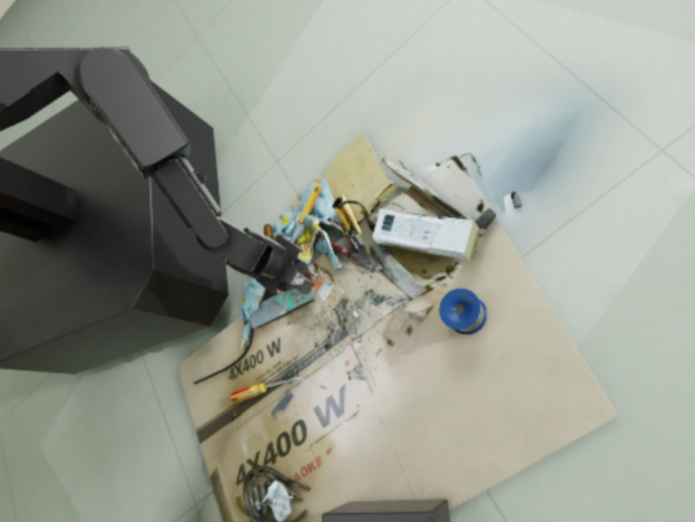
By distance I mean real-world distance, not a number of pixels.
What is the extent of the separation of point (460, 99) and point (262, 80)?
0.587 meters

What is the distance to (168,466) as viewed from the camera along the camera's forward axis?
108.7 cm

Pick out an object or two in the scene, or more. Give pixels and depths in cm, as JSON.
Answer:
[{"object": "white electronic box", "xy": [453, 242], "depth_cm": 84.5}, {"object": "tan cardboard sheet", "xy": [352, 172], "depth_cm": 105.8}, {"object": "blue patterned cloth", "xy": [319, 214], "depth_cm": 105.9}]

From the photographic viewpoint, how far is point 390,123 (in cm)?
107.8

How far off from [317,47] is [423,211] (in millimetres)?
593

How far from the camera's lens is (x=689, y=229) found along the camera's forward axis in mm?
718

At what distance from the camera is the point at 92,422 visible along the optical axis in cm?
125.5

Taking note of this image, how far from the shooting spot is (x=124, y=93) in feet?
2.389

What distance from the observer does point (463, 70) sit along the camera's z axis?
1.026 metres

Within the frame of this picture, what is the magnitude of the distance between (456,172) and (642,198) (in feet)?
1.136

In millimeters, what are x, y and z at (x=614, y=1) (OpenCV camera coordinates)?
(527, -498, 907)

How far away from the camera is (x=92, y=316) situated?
3.202 feet

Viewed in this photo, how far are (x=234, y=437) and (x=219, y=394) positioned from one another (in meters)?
0.111

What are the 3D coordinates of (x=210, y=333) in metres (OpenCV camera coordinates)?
(-0.335, 0.190, 1.149)

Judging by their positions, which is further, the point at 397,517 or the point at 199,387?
the point at 199,387

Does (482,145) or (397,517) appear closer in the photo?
(397,517)

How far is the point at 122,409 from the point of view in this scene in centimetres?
121.6

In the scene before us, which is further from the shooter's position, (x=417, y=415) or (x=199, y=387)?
(x=199, y=387)
